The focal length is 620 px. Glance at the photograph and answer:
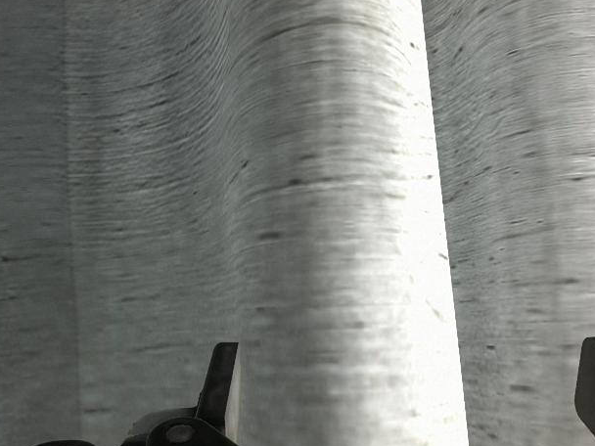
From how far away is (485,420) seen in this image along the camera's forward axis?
0.298 m

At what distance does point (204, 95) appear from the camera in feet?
0.823

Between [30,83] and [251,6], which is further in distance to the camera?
[30,83]

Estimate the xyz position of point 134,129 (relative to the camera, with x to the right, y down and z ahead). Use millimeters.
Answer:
(-75, -43, 286)

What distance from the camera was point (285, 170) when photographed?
180mm

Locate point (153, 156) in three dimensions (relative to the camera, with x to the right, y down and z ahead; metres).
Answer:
(-0.065, -0.030, 0.279)

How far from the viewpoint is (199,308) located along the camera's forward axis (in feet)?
0.827

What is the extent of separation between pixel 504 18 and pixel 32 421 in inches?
11.15

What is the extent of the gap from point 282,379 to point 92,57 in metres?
0.196

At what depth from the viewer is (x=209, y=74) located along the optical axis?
0.245 meters

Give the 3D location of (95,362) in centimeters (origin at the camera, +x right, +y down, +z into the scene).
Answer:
(-9.1, 6.3, 28.1)

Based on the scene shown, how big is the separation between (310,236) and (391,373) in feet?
0.143

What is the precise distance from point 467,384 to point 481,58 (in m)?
0.162

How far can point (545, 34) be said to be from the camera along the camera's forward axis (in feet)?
0.916

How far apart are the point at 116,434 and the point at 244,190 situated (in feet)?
0.481

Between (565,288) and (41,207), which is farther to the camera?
(41,207)

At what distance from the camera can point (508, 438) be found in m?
0.279

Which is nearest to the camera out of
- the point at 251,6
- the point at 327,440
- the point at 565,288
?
the point at 327,440

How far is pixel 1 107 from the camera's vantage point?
28.8 cm

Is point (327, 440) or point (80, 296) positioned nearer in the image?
point (327, 440)

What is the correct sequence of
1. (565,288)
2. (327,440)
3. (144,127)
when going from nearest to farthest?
(327,440) < (565,288) < (144,127)

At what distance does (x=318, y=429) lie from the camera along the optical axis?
0.168m

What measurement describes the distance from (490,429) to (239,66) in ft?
0.678
